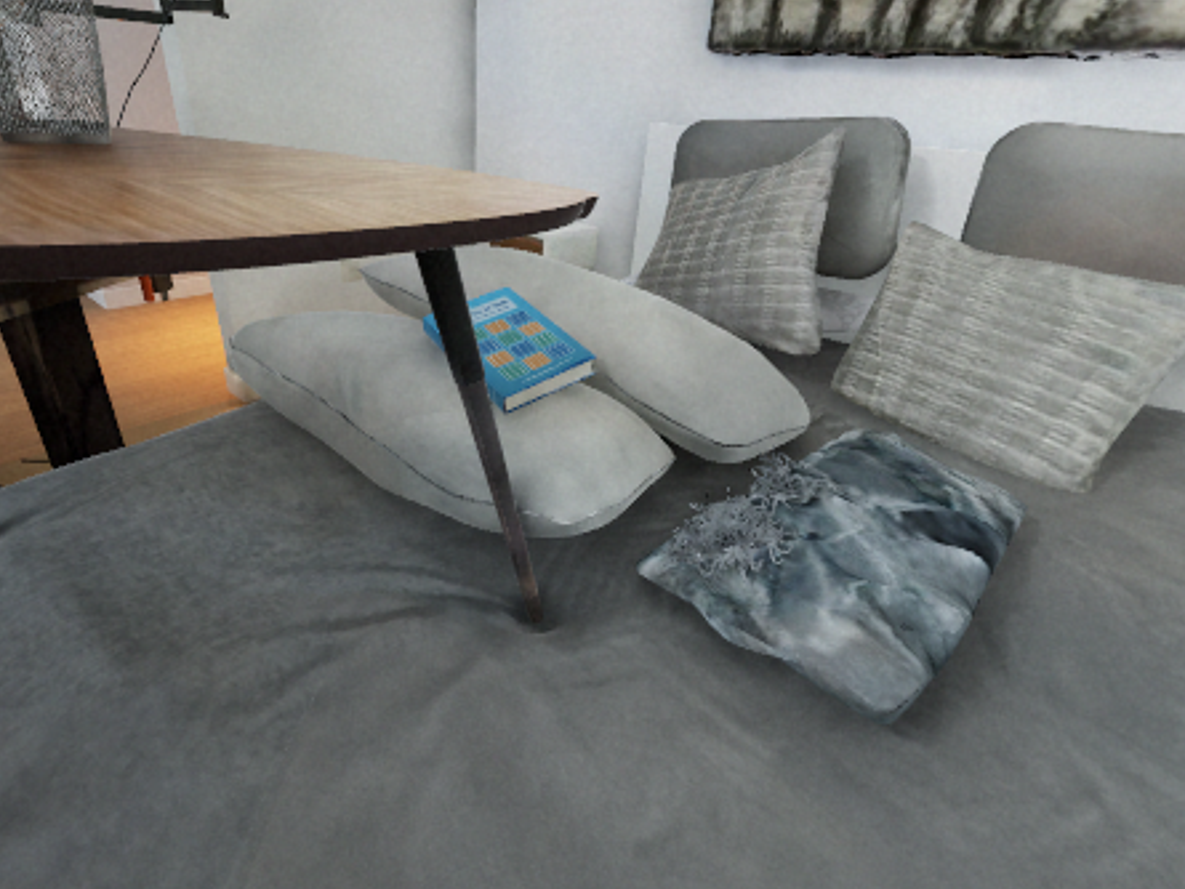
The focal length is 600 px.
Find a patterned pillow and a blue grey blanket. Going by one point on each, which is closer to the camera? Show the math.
Patterned pillow: at (981, 373), depth ≈ 114.9 cm
Blue grey blanket: at (893, 570), depth ≈ 67.1 cm
Depths: 67.1 < 114.9
Closer: blue grey blanket
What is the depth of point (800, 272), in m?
1.282
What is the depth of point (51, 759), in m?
0.547
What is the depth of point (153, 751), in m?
0.543
